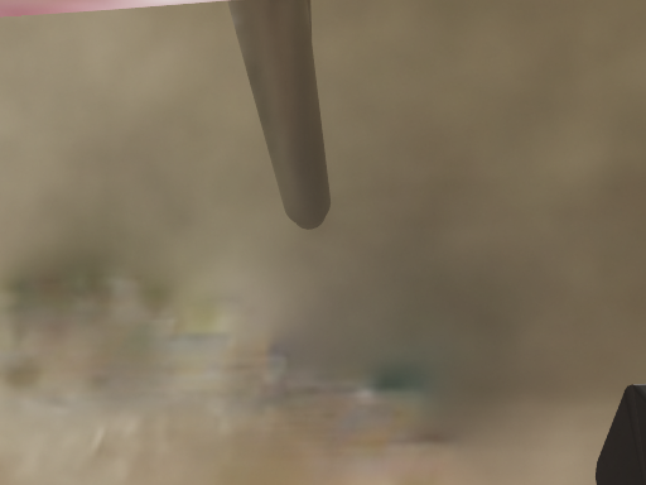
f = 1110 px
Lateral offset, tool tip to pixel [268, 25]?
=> Right by 0.035 m
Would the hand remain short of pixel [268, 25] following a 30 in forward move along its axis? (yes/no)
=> No
